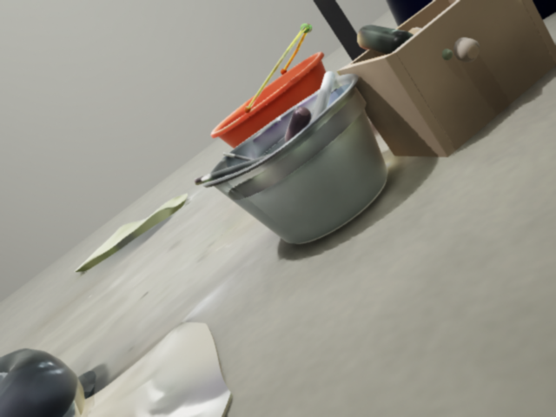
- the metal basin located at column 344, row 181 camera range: 91.0 centimeters
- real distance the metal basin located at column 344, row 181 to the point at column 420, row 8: 63.7 centimeters
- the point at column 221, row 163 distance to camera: 107.7 centimeters
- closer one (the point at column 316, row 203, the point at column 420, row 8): the point at column 316, row 203
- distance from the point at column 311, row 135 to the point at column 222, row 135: 46.6 centimeters
